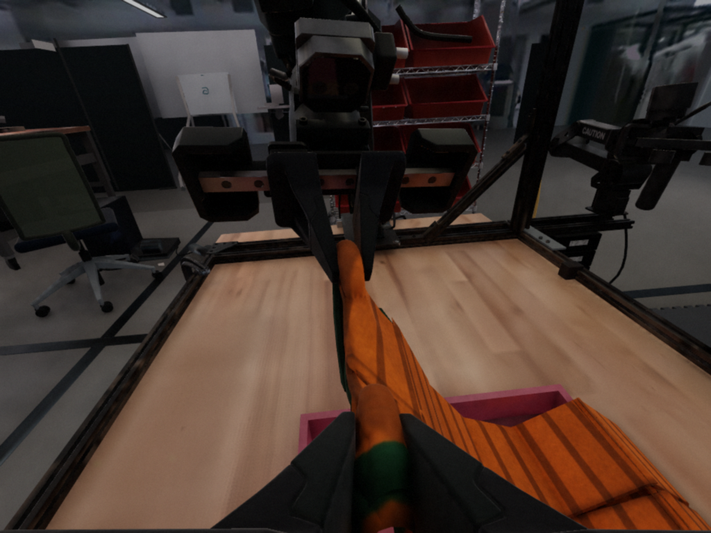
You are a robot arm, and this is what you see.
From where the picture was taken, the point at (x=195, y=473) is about 308 millimetres away.
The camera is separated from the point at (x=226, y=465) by 313 millimetres.
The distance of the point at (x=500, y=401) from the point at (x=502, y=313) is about 210 millimetres.
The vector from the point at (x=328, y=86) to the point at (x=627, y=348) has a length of 511 millimetres.
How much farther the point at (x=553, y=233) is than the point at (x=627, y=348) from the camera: 331 millimetres.
